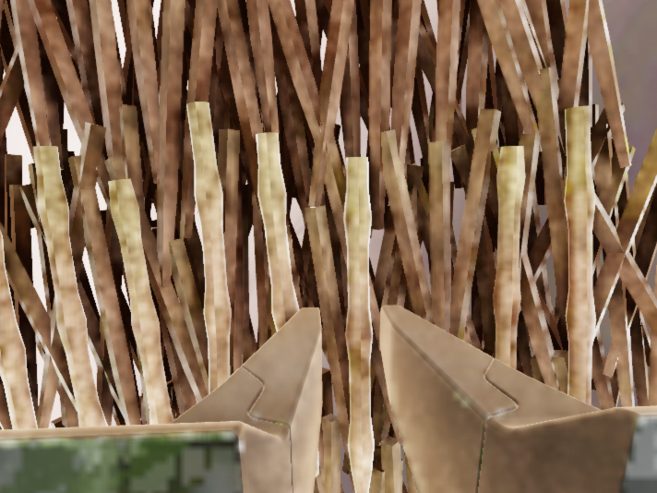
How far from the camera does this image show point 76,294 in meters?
0.114

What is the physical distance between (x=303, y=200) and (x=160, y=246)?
0.038 meters

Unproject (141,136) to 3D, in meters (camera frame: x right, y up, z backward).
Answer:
(-0.051, 0.030, -0.128)

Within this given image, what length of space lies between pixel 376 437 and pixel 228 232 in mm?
69

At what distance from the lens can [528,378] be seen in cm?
6.8

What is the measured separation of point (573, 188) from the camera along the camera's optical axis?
10.9 cm

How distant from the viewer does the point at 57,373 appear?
123 millimetres

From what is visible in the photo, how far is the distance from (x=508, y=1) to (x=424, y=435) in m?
0.097

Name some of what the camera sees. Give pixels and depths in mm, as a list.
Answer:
- stick [359, 430]: 116 mm

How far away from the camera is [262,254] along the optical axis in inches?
4.87

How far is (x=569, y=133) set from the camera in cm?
10.8

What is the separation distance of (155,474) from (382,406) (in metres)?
0.103

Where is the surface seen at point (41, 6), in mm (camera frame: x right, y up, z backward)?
(-68, 56, -110)

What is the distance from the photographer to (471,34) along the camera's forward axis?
0.387ft

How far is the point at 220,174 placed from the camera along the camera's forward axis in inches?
4.57
